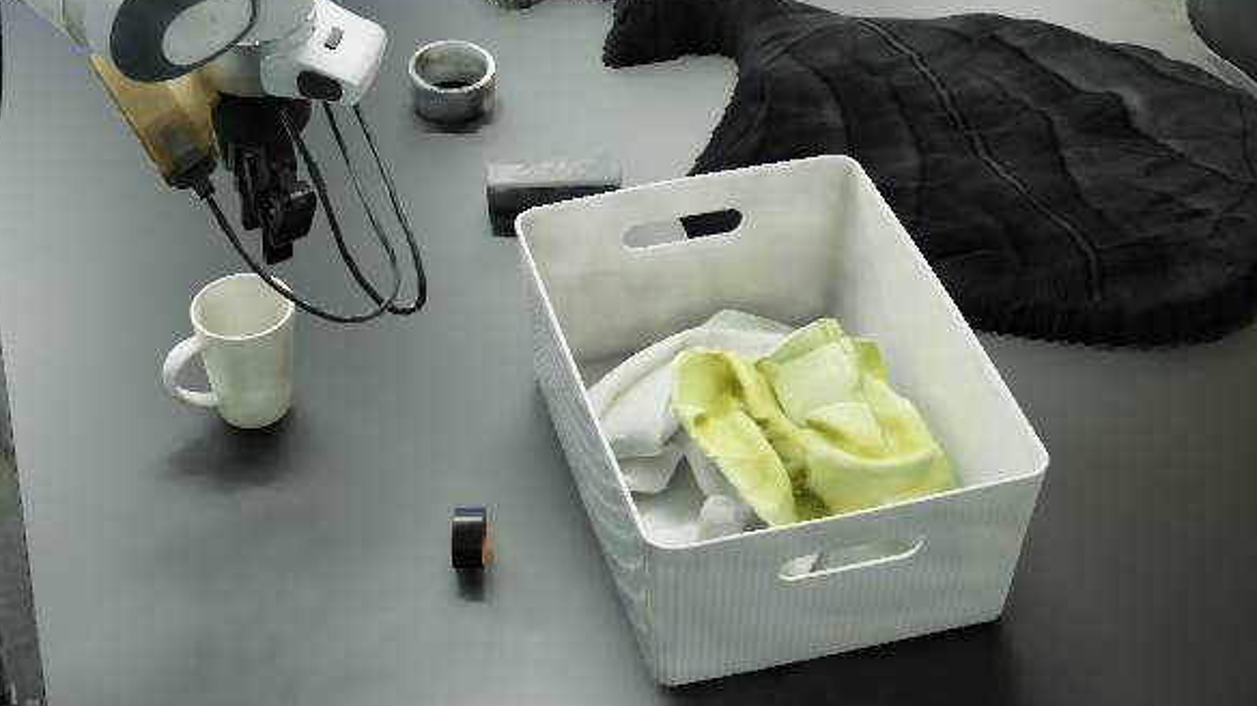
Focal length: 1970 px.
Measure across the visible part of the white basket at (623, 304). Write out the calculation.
True size ≈ 32.0 cm
Opposite edges: (566, 455), (994, 366)
Apparent size = √((994 − 566)² + (455 − 366)²) = 437 px
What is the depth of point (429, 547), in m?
1.512
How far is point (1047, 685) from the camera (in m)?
1.390
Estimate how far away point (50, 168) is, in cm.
191.0
